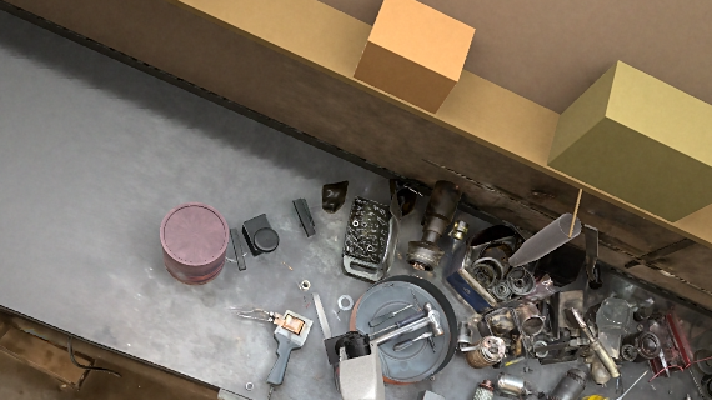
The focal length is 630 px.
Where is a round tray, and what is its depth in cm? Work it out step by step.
Position in the image: (395, 368)
Edges: (377, 282), (438, 373)
Size in pixels = sqrt((438 - 377)^2 + (373 - 282)^2) = 110 px
Physical size: about 32.3 cm
Depth = focal length * physical size / size in pixels = 630 * 32.3 / 110 = 185.0 cm
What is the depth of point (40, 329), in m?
2.54
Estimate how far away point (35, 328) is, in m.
2.54
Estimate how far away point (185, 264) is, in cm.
158.0
